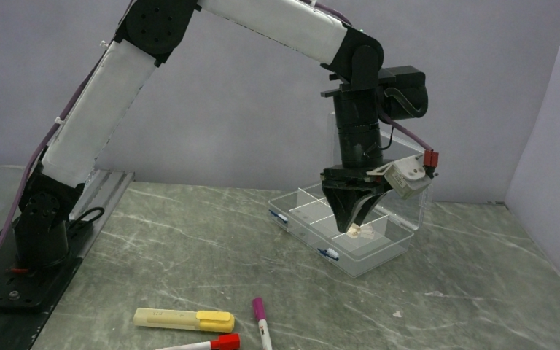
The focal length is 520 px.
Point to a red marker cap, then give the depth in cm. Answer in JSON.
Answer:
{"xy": [225, 341], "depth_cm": 59.2}

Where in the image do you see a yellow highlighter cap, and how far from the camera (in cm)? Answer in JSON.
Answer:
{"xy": [211, 323], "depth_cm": 61.7}

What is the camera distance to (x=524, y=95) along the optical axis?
92.0cm

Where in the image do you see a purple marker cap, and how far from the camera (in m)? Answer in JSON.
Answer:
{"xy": [259, 304], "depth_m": 0.657}

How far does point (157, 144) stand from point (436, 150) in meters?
0.52

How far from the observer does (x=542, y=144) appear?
908mm

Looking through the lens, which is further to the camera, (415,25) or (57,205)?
(415,25)

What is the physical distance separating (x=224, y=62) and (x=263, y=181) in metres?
0.24

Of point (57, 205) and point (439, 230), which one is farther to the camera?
point (439, 230)

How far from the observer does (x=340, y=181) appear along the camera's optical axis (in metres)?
0.71

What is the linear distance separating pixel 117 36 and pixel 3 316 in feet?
1.18

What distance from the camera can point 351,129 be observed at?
0.69 metres

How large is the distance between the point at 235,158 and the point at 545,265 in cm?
55.1

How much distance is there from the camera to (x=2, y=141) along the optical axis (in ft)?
3.18

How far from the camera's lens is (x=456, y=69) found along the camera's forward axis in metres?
0.90

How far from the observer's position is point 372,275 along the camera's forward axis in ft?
2.45

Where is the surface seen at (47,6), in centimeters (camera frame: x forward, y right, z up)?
(85.3, -38.5, 27.8)

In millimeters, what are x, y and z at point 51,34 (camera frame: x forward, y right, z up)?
(874, -387, 238)

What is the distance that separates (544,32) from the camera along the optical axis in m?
0.87

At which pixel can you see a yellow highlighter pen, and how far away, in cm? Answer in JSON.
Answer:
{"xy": [182, 317], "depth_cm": 62.1}
